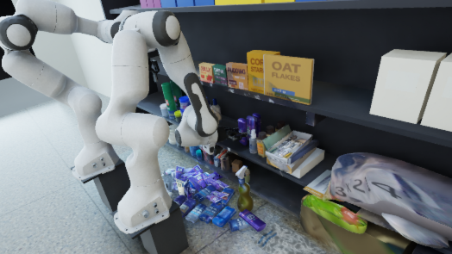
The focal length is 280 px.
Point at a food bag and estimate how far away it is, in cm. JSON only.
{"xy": [352, 221], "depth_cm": 94.6}
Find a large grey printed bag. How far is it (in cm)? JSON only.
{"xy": [448, 196], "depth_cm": 82.6}
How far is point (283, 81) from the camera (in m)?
0.997
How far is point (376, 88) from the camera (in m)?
0.811
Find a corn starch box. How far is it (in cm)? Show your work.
Position in the image: (254, 75)
Endpoints: (260, 92), (263, 50)
Apparent size = √((263 − 260)² + (92 − 50)²) = 42 px
Actual size ≈ 15.5 cm
Depth = focal length × actual size ÷ apparent size = 280 × 15.5 ÷ 42 = 103.3 cm
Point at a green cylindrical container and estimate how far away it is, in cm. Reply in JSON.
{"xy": [168, 90], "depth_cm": 163.3}
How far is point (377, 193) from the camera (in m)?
0.866
